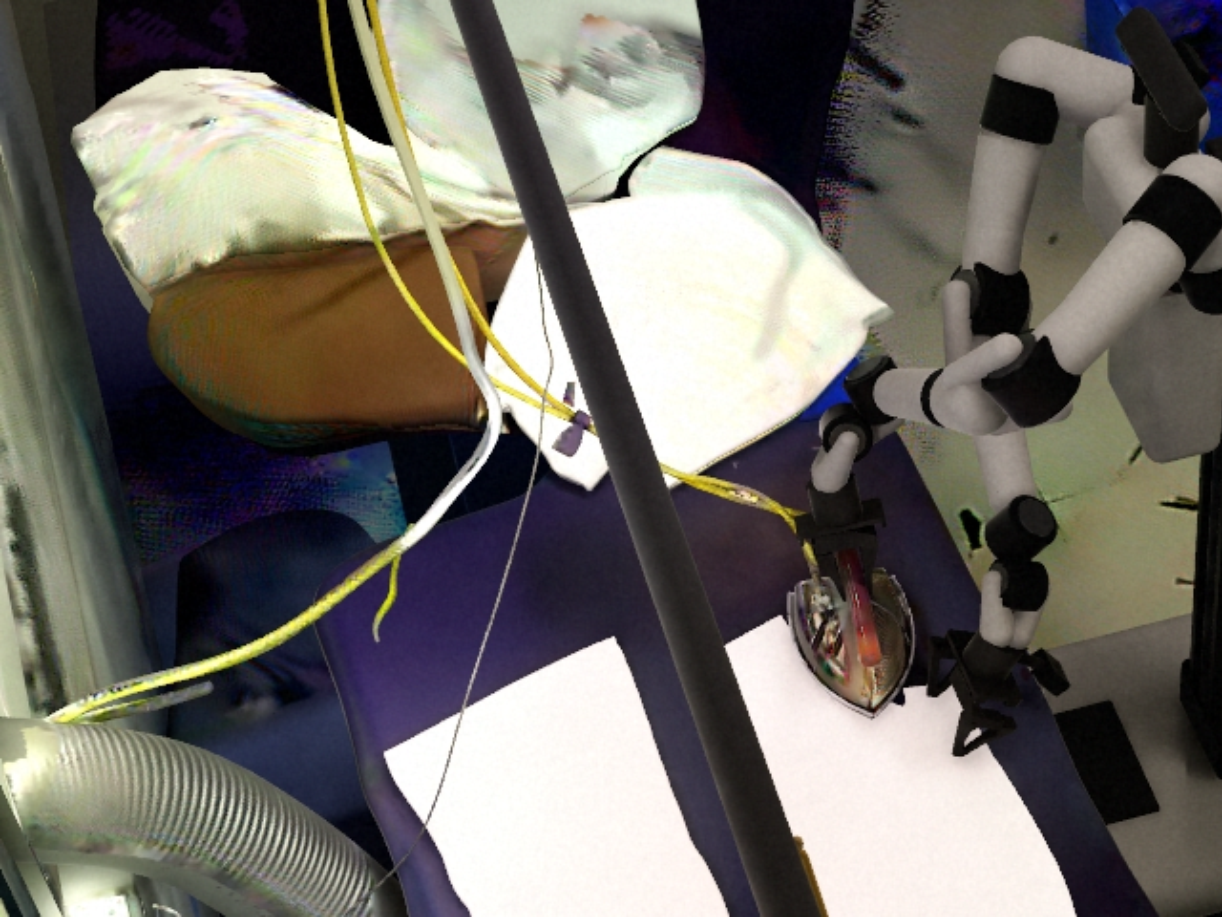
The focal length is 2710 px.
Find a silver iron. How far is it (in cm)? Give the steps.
Position in the image: (833, 652)
Endpoints: (794, 588), (910, 669)
Size in the image = √((910 − 794)² + (669 − 588)²) = 141 px
Real size ≈ 17.4 cm
Depth = focal length × real size / size in the image = 2710 × 17.4 / 141 = 334.4 cm
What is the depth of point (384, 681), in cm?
322.0
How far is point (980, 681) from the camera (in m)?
3.009
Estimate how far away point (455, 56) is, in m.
3.810
